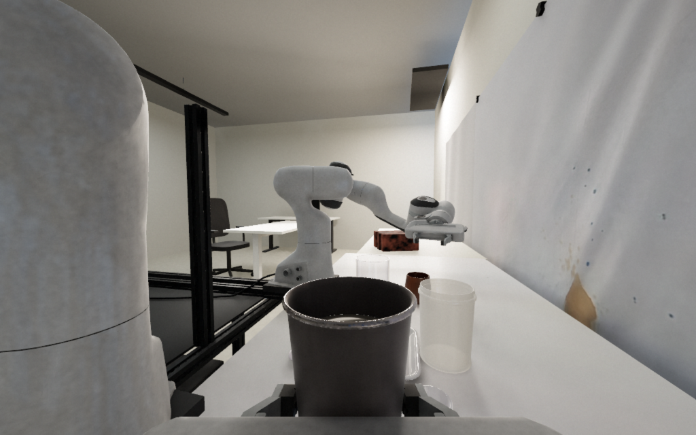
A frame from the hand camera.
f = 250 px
Distance of the surface at (x=118, y=126) relative to the brick near (x=389, y=240)? Round it. 55 in
Distance of the plastic cup near (x=453, y=297) relative to the surface at (x=405, y=338)? Round it. 12 in
Distance of the surface at (x=508, y=351) relative to the dark grey metal cup near (x=345, y=323)? Round it. 21 in
Distance of the surface at (x=107, y=66) relative to the surface at (x=446, y=425)? Round it. 11 in
